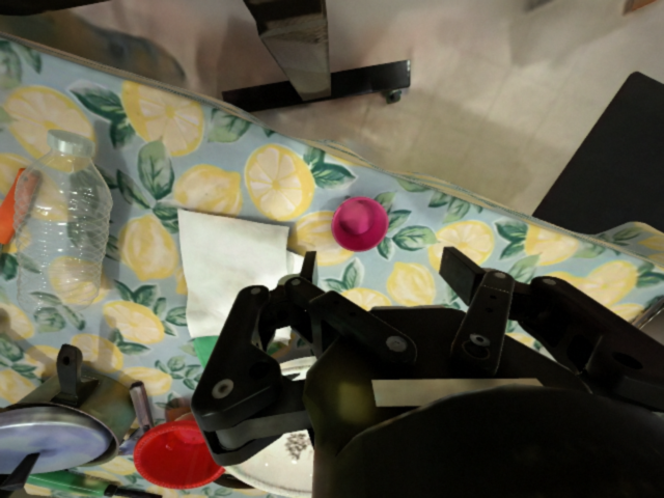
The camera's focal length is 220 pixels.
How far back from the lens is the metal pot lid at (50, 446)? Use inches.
around 12.2 inches
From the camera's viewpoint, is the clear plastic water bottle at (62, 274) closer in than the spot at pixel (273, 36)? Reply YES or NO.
YES
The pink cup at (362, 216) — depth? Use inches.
around 10.2 inches
